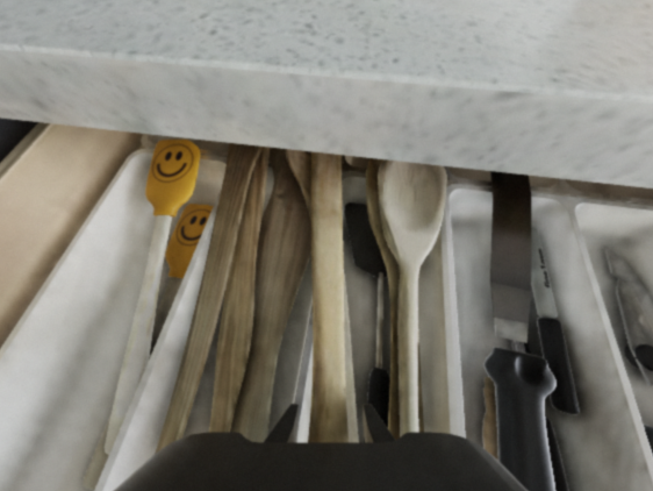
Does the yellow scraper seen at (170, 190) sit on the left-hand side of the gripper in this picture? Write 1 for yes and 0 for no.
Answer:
1
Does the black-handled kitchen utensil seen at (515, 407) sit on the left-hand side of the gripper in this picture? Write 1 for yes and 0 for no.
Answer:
0
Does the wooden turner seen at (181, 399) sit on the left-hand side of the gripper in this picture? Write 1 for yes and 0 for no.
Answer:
1
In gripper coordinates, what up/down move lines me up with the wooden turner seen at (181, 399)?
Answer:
down 16 millimeters
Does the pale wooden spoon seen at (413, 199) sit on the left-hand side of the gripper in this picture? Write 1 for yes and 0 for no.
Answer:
0
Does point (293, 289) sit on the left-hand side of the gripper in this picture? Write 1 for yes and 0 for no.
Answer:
1
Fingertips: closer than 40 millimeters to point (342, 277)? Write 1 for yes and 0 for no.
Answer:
0
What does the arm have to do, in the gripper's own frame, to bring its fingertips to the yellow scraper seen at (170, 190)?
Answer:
left 136 millimeters, then up 122 millimeters, then forward 79 millimeters
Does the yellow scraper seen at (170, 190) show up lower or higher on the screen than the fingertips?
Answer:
higher
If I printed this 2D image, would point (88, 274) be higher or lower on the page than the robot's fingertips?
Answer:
higher
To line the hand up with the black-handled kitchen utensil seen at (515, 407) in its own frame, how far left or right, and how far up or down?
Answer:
right 108 millimeters, then down 12 millimeters
